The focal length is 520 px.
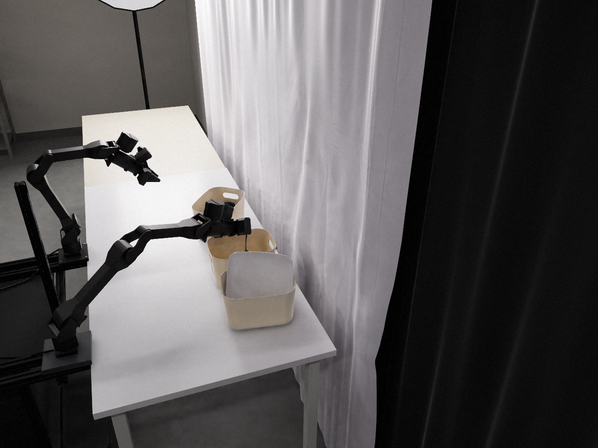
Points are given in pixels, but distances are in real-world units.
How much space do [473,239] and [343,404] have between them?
1039 mm

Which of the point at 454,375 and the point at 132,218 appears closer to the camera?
the point at 454,375

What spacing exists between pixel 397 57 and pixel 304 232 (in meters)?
0.957

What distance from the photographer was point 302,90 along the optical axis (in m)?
1.764

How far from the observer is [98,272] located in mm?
1605

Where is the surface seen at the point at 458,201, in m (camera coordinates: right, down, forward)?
(0.366, -0.051, 1.189)

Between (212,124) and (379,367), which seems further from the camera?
(212,124)

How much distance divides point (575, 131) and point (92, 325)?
1.563 m

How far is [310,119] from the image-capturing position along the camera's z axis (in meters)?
1.728

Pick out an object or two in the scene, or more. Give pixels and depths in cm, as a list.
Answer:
- cream bin (275, 313): 174.2 cm

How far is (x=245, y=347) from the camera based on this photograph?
169.0cm

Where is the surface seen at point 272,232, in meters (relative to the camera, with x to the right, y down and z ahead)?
(-0.127, 0.039, 2.496)

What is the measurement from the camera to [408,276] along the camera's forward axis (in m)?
1.476

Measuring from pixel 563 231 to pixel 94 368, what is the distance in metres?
1.371

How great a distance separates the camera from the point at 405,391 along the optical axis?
5.118ft

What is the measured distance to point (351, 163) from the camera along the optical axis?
152.9 centimetres

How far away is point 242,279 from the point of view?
1815mm

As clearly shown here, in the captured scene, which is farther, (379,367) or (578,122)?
(379,367)
